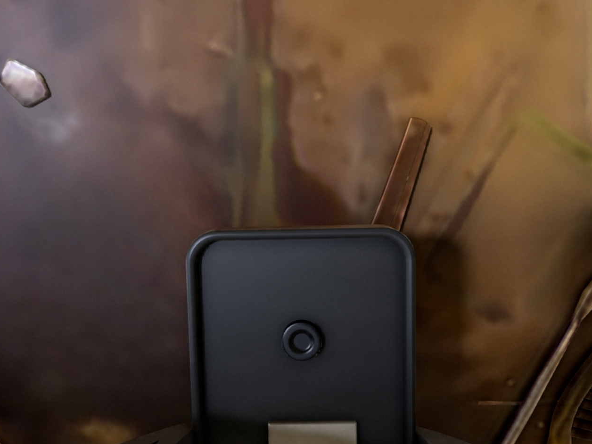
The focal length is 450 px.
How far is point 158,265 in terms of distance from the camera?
14.2cm

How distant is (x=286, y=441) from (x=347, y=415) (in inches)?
0.58

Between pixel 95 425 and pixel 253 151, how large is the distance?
0.11 metres

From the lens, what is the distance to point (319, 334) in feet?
0.32

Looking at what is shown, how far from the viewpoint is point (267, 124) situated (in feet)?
0.44

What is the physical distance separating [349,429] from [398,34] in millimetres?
107

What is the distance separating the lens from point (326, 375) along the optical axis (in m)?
0.10

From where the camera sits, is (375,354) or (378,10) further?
(378,10)

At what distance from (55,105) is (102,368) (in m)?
0.09

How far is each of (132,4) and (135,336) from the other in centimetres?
10.1

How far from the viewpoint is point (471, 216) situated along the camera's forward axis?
144mm

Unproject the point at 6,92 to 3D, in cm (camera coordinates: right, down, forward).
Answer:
(-8.3, -3.7, 12.9)

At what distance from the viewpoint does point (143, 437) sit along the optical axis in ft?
0.32

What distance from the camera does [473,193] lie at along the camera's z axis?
142mm

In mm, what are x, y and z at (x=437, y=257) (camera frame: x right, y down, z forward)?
(46, 11, 146)

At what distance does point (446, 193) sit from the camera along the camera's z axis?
0.465 feet

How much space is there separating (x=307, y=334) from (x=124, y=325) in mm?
76

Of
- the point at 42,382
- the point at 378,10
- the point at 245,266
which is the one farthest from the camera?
the point at 42,382

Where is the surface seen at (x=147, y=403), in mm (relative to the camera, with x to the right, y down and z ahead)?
(-51, 62, 153)

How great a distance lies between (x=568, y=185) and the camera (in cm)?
14.3

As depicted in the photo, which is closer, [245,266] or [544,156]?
[245,266]

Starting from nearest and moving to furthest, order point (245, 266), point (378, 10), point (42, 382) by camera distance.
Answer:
1. point (245, 266)
2. point (378, 10)
3. point (42, 382)
